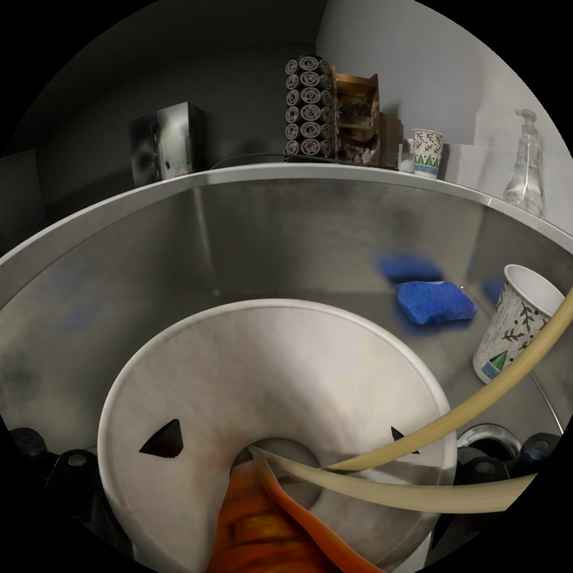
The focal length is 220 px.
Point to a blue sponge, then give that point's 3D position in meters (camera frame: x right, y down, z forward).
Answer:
(432, 300), at (0.194, 0.018, 0.240)

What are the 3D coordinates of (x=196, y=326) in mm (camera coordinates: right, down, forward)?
(-30, 13, 67)

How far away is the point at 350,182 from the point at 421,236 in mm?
128

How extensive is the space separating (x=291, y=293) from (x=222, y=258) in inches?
4.15

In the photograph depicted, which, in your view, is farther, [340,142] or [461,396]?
[340,142]

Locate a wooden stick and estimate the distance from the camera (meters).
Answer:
[389,494], 0.023 meters

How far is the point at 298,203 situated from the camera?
0.772 ft

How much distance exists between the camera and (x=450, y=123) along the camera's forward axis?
324 millimetres

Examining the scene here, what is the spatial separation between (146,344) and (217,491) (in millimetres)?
82

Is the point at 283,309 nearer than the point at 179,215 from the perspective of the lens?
Yes

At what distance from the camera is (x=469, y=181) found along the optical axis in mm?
313

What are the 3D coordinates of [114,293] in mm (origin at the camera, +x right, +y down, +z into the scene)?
(-108, 4, 106)

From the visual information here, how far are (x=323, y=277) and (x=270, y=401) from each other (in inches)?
8.27

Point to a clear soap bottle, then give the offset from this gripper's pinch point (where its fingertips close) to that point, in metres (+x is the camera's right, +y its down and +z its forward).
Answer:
(515, 200), offset (0.327, -0.183, 0.091)

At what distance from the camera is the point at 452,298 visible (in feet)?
0.796

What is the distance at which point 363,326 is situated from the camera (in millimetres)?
68

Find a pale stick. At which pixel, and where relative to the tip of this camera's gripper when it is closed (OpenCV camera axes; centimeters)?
(422, 438), offset (3.3, -2.5, -3.8)

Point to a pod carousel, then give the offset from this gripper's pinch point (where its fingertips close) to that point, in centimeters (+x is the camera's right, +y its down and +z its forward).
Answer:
(305,102), offset (6.2, -63.1, 42.8)

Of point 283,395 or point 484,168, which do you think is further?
point 484,168

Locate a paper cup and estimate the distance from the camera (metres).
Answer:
(432, 140), 0.328 metres

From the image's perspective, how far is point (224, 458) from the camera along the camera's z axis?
0.091 meters

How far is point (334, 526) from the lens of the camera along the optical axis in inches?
1.56

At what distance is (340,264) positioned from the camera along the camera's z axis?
27.8cm
